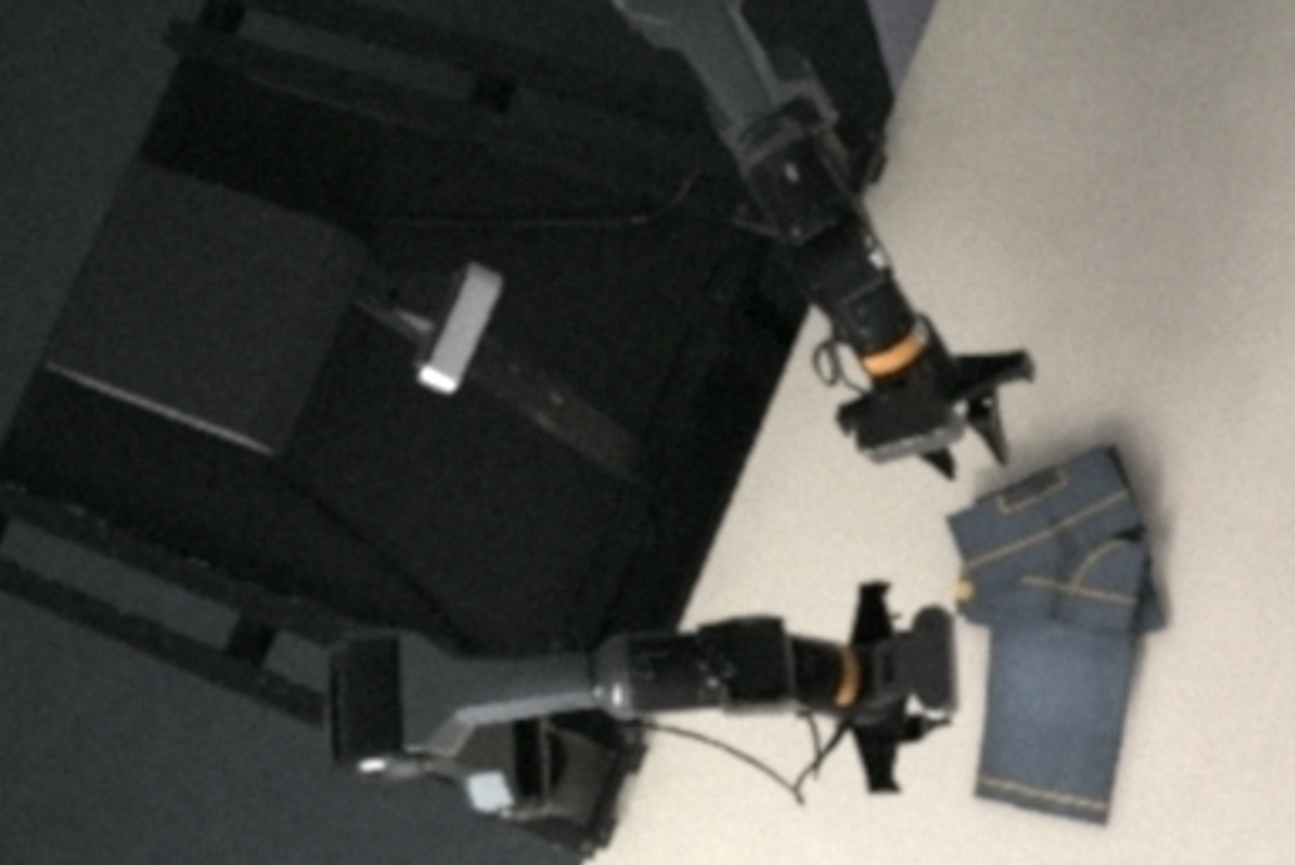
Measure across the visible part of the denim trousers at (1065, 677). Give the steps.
Actual size ~ 30.7 cm
Opposite edges: (1045, 468), (1080, 820)
Size in pixels = sqrt((1080 - 1045)**2 + (820 - 468)**2) = 354 px
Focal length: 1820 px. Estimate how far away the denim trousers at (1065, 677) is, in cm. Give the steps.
Depth = focal length * actual size / size in pixels = 1820 * 30.7 / 354 = 157.8 cm
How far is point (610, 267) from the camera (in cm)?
179.3
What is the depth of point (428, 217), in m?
1.858
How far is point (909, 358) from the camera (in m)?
1.336
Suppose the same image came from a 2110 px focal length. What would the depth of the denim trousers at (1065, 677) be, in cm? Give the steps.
Depth = focal length * actual size / size in pixels = 2110 * 30.7 / 354 = 183.0 cm
